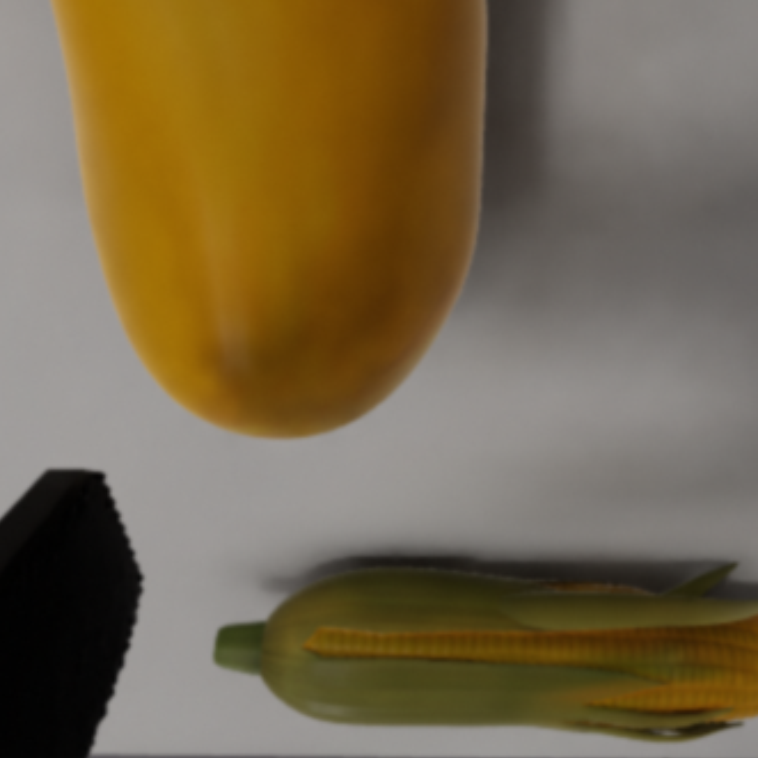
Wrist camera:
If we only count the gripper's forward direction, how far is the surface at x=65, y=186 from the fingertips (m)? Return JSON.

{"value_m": 0.090}

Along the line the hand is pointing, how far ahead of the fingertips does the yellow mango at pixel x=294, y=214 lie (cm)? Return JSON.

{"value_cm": 2.6}

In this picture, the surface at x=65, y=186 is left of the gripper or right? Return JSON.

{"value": "left"}

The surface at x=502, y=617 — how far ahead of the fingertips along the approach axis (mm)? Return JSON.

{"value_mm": 96}

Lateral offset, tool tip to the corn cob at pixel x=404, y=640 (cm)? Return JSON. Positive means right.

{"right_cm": -3.4}

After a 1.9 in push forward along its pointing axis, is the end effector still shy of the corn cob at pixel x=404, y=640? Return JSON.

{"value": true}

